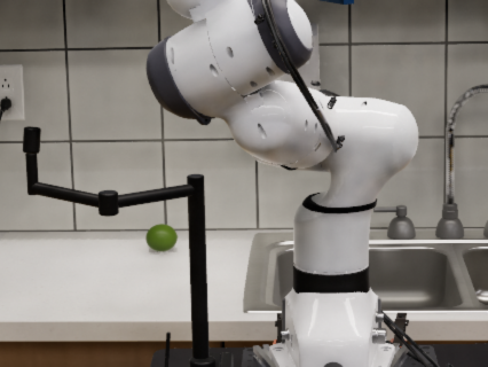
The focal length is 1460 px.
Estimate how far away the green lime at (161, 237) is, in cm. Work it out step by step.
Actual span ≈ 6.3 cm
Edge pixels: (147, 231), (175, 244)
Span in the image = √((175 − 147)² + (244 − 231)²) = 31 px
Depth = focal length × actual span ÷ span in the image = 1460 × 6.3 ÷ 31 = 296.7 cm
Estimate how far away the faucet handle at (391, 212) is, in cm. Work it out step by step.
Actual span ≈ 6.9 cm
Edge pixels: (373, 212), (406, 212)
Span in the image = 406 − 373 = 33 px
Depth = focal length × actual span ÷ span in the image = 1460 × 6.9 ÷ 33 = 305.3 cm
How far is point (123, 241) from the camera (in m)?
3.15
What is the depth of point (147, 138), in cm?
317.9
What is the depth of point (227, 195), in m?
3.19
